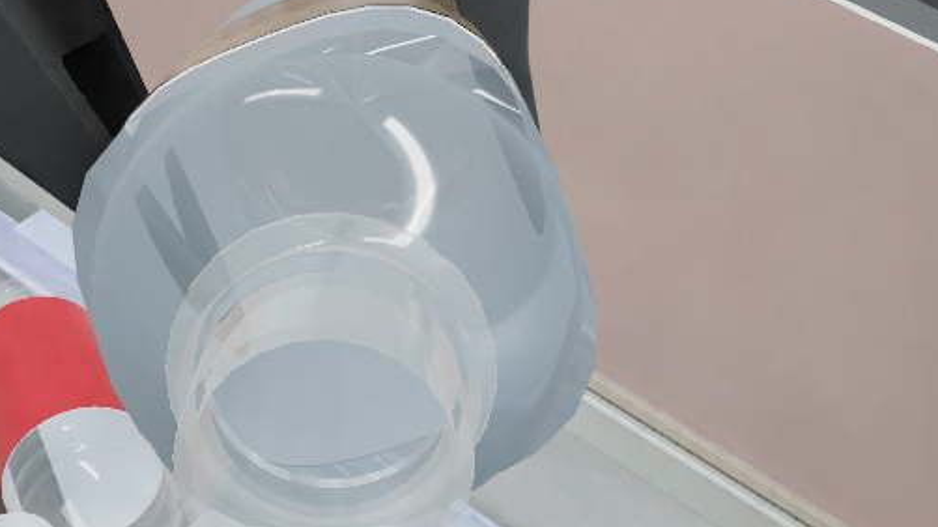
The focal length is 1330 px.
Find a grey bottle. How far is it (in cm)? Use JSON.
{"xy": [339, 288], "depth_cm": 12.6}
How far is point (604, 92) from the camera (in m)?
0.590
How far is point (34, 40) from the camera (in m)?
0.197
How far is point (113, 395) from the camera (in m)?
0.517
